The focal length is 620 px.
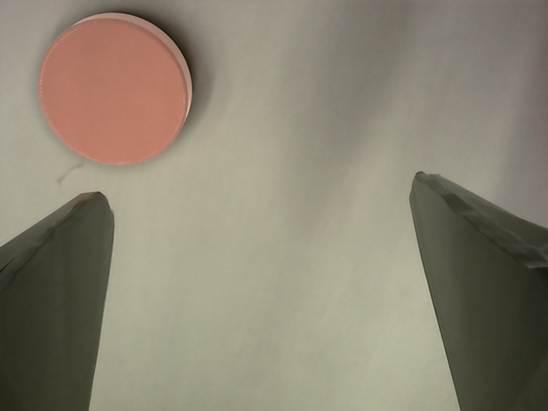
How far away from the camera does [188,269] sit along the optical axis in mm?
283

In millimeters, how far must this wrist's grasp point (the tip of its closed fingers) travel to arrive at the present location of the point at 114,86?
106

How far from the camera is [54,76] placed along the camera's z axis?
0.23 m

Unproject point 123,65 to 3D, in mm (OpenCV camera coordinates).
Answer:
(-54, -51, 226)

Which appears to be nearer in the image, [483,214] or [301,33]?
[483,214]

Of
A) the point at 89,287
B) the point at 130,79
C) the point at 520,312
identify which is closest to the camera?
the point at 520,312

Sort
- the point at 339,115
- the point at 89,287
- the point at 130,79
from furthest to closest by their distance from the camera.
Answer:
the point at 339,115, the point at 130,79, the point at 89,287

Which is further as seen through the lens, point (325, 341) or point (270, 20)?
point (325, 341)

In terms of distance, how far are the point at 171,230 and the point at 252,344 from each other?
0.235 feet

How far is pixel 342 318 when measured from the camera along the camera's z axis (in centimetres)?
29.7

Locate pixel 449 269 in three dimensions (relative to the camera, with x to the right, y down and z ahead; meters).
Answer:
(0.035, 0.013, 0.126)

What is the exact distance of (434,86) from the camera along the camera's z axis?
0.25 m

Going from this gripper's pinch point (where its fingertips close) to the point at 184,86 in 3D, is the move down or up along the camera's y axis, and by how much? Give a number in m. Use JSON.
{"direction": "up", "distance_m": 0.037}

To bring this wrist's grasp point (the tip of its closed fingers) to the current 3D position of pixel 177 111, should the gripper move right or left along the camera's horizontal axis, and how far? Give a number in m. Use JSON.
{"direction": "left", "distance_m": 0.032}

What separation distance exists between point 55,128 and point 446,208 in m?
0.16

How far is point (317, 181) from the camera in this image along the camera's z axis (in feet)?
0.88

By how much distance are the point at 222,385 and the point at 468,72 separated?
0.613ft

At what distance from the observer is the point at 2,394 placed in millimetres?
90

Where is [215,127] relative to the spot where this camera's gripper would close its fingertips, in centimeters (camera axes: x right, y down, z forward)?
(-2.0, -2.5, 11.1)

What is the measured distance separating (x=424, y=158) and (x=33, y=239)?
0.19 m

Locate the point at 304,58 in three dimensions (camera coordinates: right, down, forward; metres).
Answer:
(0.012, -0.058, 0.245)

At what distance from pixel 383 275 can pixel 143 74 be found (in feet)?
0.46

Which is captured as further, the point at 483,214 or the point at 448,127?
the point at 448,127

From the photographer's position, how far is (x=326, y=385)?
31.3 centimetres

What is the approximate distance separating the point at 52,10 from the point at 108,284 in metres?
0.12

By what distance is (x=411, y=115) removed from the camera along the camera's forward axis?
256mm

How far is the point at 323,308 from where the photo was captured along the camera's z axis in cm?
29.4
